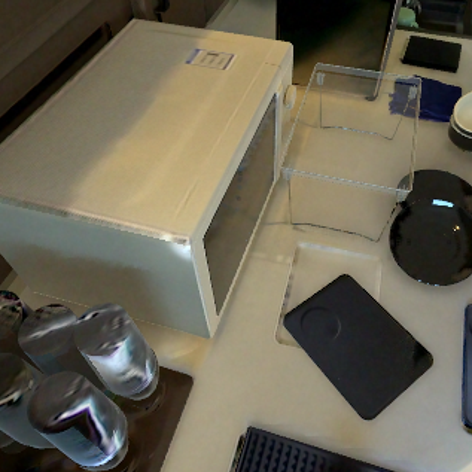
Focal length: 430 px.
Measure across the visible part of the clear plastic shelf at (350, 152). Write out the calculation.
Physical span ~ 21.4 cm
Opposite edges: (285, 143), (413, 162)
Span in the image = sqrt((413 - 285)**2 + (162 - 143)**2) = 129 px
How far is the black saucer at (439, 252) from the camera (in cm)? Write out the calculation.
Physical span ~ 15.1 cm
Opposite edges: (436, 199), (436, 285)
Span in the image = 285 - 199 = 86 px
Depth = focal length * physical span / span in the image = 430 * 15.1 / 86 = 75.5 cm
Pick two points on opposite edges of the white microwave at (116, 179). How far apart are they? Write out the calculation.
Physical span ~ 48.5 cm
Opposite edges: (83, 304), (159, 22)
Span in the image = sqrt((159 - 83)**2 + (304 - 22)**2) = 292 px
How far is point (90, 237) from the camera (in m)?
0.49
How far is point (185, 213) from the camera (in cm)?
47.7
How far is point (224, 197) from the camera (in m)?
0.52
